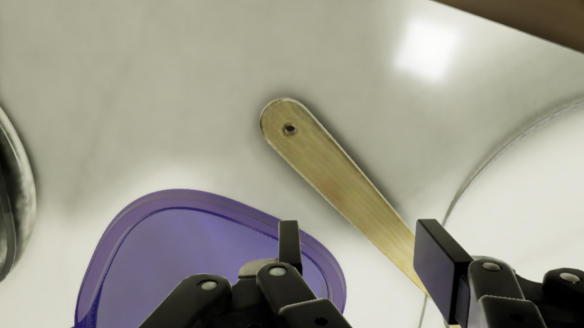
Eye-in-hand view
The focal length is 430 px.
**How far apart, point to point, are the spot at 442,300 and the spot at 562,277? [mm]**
Roughly 36 millimetres.

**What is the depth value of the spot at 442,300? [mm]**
Roughly 138 millimetres.

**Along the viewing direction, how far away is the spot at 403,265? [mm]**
Roughly 271 millimetres.

